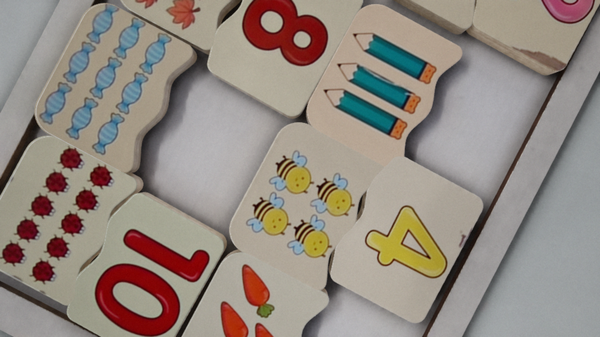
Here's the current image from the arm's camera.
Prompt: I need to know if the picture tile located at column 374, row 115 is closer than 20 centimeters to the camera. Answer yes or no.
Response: yes

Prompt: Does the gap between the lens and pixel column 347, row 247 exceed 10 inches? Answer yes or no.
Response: no

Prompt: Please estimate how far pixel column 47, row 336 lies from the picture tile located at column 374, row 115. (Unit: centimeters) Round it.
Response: Around 10 centimeters.

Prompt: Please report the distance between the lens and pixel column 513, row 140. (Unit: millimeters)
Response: Maybe 138 millimeters.

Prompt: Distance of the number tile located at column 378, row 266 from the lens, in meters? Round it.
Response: Its depth is about 0.13 meters.

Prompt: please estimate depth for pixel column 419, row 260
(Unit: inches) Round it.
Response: Roughly 5 inches from the viewpoint.

